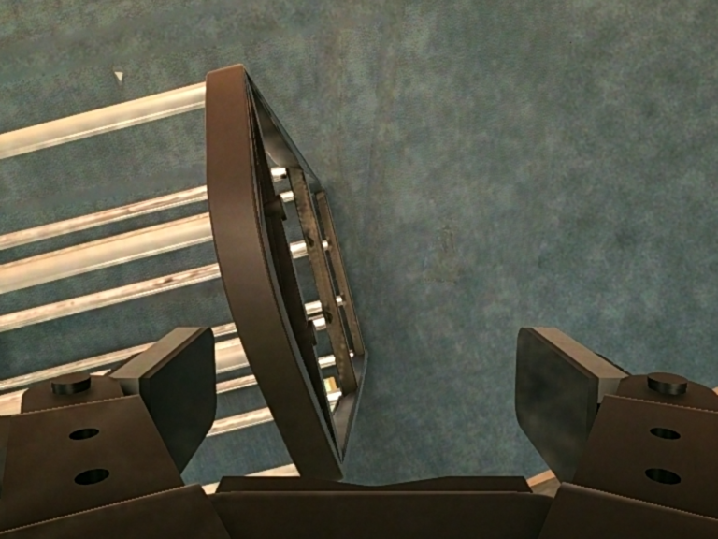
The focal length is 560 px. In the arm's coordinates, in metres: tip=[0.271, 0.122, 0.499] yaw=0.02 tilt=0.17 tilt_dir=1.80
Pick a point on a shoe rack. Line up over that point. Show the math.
Shoe rack: pixel (285, 348)
Where the gripper would land: (376, 306)
Gap right in the image ≈ -0.026 m
Gap up in the image ≈ 0.001 m
Image right, in the arm's axes = (cos(yaw), sin(yaw)) = (cos(0.02), sin(0.02)) = (1.000, 0.020)
Image up, in the arm's axes = (-sin(yaw), cos(yaw)) = (-0.020, 1.000)
Move = gap right · image right + gap up · image up = -0.026 · (1.000, 0.020) + 0.001 · (-0.020, 1.000) = (-0.026, 0.000) m
Goal = tip + move = (0.271, 0.122) + (-0.026, 0.000) = (0.245, 0.122) m
Distance to move = √((-0.026)² + 0.000²) = 0.026 m
Already lined up (within 0.02 m)? 0.026 ≥ 0.02, so no
